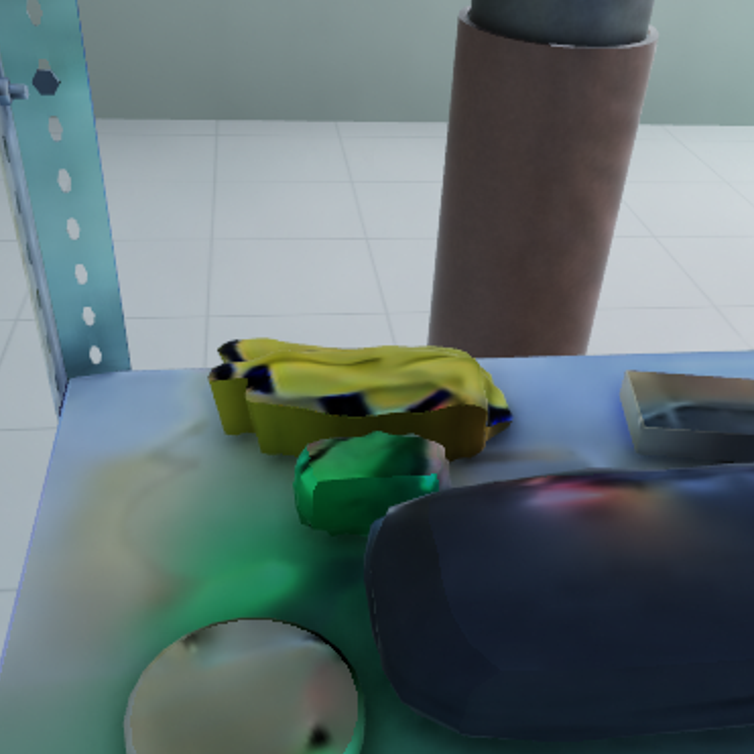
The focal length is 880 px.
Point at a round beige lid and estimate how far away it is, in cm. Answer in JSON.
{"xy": [257, 716], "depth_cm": 31.1}
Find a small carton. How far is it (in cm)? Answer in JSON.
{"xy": [730, 433], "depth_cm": 46.0}
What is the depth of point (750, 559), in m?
0.350
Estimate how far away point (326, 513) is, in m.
0.391
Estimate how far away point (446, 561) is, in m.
0.340
